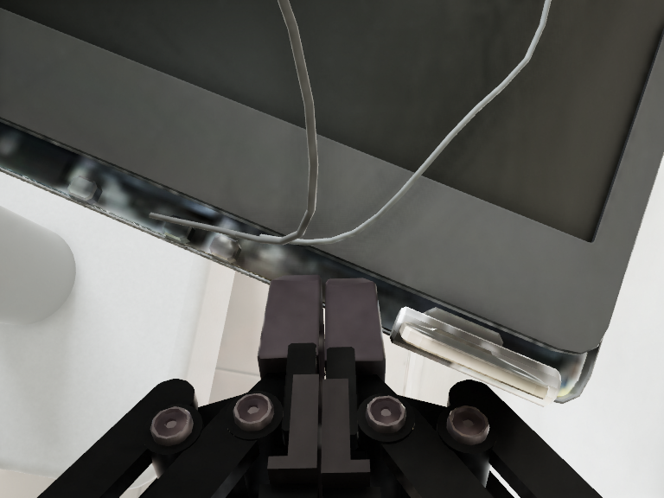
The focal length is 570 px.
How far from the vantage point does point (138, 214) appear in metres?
0.107

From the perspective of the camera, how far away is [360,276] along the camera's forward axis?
10.5 centimetres

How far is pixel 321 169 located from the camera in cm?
10.5

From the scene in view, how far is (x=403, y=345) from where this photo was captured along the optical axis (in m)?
0.089

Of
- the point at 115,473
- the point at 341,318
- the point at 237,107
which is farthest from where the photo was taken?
the point at 237,107

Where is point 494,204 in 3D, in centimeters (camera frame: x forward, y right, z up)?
(10.6, 3.0, 0.8)

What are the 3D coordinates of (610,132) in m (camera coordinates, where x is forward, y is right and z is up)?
(0.109, 0.053, 0.022)

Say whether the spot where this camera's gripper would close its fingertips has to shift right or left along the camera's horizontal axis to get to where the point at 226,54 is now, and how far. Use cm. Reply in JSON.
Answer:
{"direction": "left", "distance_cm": 1.9}

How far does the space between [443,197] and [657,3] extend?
61mm

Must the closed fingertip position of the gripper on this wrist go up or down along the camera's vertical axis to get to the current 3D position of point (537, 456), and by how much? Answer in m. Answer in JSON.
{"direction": "down", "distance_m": 0.017}

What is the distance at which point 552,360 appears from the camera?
10.2cm

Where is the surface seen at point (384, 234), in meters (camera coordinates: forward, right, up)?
(0.103, 0.009, 0.003)

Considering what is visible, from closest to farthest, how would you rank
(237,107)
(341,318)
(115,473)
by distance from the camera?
(115,473)
(341,318)
(237,107)

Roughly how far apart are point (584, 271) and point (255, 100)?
68 millimetres

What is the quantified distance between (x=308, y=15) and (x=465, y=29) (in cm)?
3.1

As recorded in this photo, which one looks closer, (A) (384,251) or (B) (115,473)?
(B) (115,473)

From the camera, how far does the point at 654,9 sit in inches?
4.51

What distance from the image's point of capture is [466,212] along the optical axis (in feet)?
0.340

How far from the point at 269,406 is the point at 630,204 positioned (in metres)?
0.076

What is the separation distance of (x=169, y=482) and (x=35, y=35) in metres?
0.091

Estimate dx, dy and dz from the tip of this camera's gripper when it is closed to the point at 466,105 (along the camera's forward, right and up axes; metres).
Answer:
(0.006, 0.027, 0.035)

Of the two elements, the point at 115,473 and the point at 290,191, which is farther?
the point at 290,191

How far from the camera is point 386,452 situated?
0.222 feet

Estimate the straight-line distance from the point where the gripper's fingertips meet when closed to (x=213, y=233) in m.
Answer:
0.023

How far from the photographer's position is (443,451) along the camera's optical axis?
67 mm

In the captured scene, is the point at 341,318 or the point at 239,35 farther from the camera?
the point at 239,35
